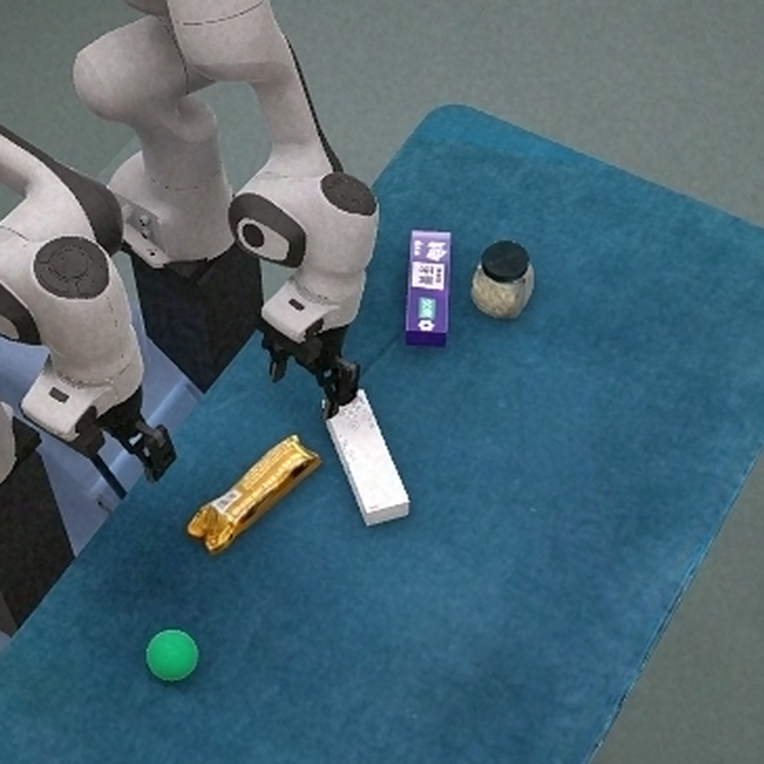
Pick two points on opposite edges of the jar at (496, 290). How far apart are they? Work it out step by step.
Real span ≈ 8.9 cm
Opposite edges: (471, 290), (531, 292)
Span in the image = sqrt((531 - 471)^2 + (292 - 290)^2) = 60 px
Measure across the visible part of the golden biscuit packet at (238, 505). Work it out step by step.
Real span ≈ 19.0 cm
Opposite edges: (200, 539), (304, 448)
Span in the image = sqrt((304 - 200)^2 + (539 - 448)^2) = 138 px
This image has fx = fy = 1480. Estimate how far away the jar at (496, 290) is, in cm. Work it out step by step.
Distance = focal length * real span / span in the image = 1480 * 8.9 / 60 = 219.5 cm
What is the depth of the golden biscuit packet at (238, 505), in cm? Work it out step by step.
Distance = focal length * real span / span in the image = 1480 * 19.0 / 138 = 203.8 cm
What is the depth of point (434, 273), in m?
2.16
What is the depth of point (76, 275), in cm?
137.2
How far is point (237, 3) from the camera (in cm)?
159.7
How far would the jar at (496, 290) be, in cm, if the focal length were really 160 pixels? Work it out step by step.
Distance = focal length * real span / span in the image = 160 * 8.9 / 60 = 23.7 cm
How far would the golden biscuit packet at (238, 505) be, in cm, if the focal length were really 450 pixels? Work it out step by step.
Distance = focal length * real span / span in the image = 450 * 19.0 / 138 = 62.0 cm
